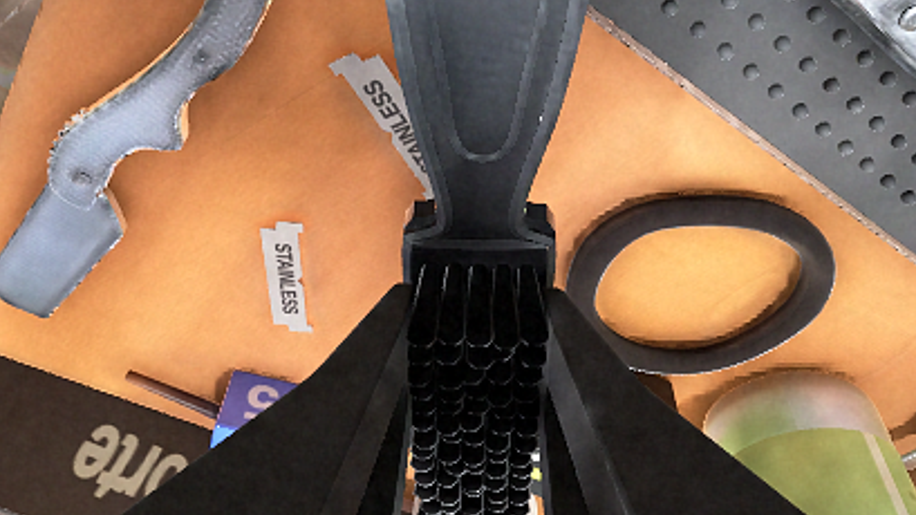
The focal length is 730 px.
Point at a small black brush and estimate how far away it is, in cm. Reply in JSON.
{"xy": [475, 32], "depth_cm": 8.4}
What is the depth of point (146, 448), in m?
0.24
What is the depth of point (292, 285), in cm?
19.9
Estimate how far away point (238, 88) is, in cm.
16.2
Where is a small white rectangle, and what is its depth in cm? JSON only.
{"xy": [290, 310], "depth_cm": 20.6}
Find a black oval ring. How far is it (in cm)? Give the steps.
Pixel: (800, 310)
Edges: (566, 285), (833, 285)
Size in the image = 833 - 566 = 267 px
Real size ≈ 6.8 cm
Depth = focal length · real size / size in the image = 730 · 6.8 / 267 = 18.6 cm
